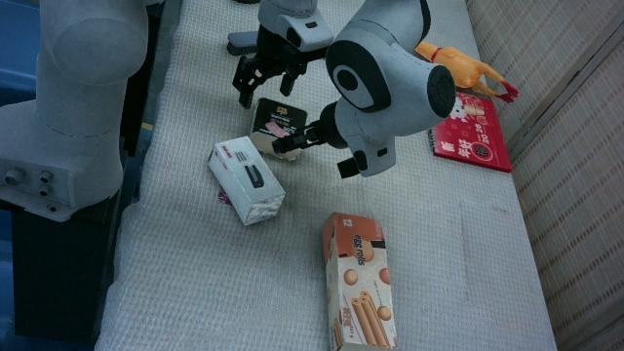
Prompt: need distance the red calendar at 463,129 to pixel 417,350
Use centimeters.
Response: 54.4 cm

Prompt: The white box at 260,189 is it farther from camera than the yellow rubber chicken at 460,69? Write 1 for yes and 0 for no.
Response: 0

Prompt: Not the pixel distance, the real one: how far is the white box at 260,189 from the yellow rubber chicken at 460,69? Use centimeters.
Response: 63.7 cm

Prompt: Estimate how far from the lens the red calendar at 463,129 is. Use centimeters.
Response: 133.0 cm

